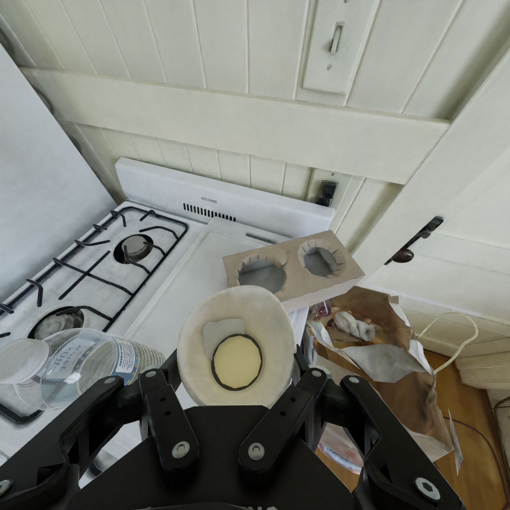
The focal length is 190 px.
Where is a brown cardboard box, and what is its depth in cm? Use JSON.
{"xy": [312, 262], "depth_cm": 41.5}
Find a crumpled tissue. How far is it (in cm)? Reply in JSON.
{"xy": [359, 326], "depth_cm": 52.6}
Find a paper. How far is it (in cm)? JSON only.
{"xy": [394, 357], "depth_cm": 44.5}
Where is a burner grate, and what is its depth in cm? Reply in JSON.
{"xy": [2, 306], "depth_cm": 36.5}
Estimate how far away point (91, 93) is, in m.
0.410
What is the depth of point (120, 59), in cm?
35.7
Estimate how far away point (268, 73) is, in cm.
30.5
